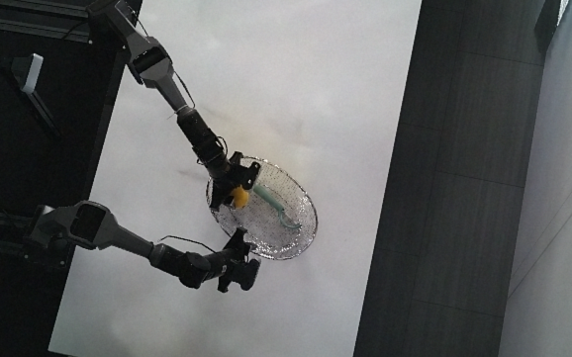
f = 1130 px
Taking depth into account, what's the distance between the teal peeler near (275, 204) and point (355, 292), in feet? Format: JSON
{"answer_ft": 1.0}
Find the distance between the teal peeler near (275, 204) and the camera. (Unit: feet) Format: JSON
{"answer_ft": 9.3}
In this image, is point (181, 178) over 20 ft away from the camera? Format: JSON
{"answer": false}
point (471, 153) vs point (377, 190), which is further away
Format: JSON
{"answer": "point (471, 153)"}
